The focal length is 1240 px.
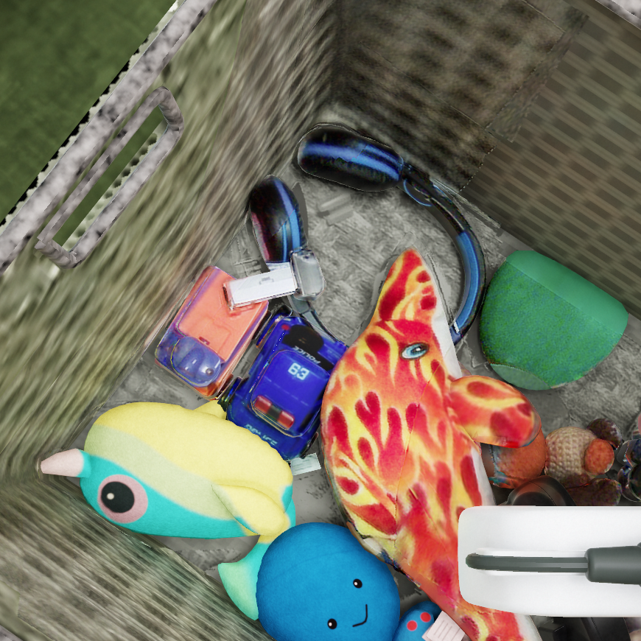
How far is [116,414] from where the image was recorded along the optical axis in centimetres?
78.3

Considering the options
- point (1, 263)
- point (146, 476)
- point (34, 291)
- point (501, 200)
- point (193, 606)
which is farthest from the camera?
point (501, 200)

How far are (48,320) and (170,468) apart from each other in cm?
16.6

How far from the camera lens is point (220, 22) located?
589mm

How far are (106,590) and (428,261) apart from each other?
0.351 meters

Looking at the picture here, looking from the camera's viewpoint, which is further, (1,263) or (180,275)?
(180,275)

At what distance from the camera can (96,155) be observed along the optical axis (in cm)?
55.9

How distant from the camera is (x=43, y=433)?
76.0cm

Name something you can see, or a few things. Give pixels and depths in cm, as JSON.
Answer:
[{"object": "orange plush toy", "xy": [412, 391], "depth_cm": 74.9}, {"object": "yellow plush toy", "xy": [169, 488], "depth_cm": 76.1}, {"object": "orange toy vehicle", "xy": [197, 334], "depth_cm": 79.8}, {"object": "headphones", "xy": [340, 146], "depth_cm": 82.2}]

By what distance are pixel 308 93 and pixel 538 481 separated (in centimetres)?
28.8

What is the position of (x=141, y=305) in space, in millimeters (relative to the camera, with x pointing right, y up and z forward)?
(-109, 9, 757)

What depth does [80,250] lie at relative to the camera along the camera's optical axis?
60.3 centimetres

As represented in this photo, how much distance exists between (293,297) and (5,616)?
342 millimetres

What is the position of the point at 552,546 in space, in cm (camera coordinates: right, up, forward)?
(7.6, -7.4, 40.9)

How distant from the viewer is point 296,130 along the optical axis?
2.728ft

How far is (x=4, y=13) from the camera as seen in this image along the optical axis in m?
0.891

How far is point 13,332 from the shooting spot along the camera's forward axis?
1.962ft
